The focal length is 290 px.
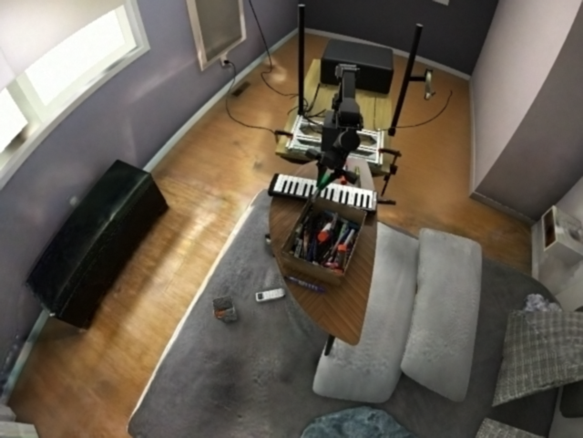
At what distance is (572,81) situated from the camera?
1.06 meters

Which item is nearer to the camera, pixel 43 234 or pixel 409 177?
pixel 43 234

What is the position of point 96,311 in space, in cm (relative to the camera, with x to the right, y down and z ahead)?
(-146.0, 69.1, 175.9)

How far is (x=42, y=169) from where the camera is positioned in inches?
55.00

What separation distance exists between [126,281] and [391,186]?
7.336 feet

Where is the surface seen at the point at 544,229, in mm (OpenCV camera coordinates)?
(1774, 74, 1500)

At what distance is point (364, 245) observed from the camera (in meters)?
0.97

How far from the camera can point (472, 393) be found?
1054 mm

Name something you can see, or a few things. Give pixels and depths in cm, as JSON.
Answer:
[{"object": "brown cardboard box", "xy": [311, 270], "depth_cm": 87.7}, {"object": "checkered pillow", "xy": [552, 356], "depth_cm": 79.0}, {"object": "light gray cushion", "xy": [435, 312], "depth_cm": 104.2}, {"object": "black pen holder", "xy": [226, 319], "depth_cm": 132.0}, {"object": "bench", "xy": [57, 286], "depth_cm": 140.7}]

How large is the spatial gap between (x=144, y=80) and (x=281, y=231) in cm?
187.8

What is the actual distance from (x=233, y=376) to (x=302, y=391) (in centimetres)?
31.6

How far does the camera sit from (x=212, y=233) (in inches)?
83.15

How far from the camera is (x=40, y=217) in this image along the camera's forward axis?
148.7 cm

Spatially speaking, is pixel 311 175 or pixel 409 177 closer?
pixel 311 175

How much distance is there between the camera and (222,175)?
7.886ft

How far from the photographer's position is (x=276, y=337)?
1.26 m

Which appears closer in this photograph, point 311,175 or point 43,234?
point 311,175

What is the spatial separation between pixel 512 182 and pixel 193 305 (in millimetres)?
2496
